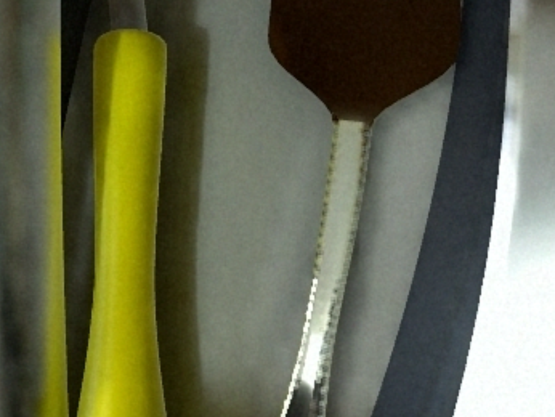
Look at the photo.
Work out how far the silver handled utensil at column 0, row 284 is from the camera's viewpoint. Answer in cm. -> 8.9 centimetres
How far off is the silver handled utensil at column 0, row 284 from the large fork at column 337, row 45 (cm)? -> 7.6 centimetres
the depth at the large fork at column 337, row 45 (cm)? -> 10.9 centimetres
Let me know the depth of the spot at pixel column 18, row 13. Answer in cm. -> 8.3 centimetres
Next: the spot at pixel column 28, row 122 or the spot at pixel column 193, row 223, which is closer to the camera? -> The spot at pixel column 28, row 122
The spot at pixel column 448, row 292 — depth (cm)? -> 10.0 centimetres
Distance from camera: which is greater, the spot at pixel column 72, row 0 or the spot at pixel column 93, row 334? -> The spot at pixel column 72, row 0
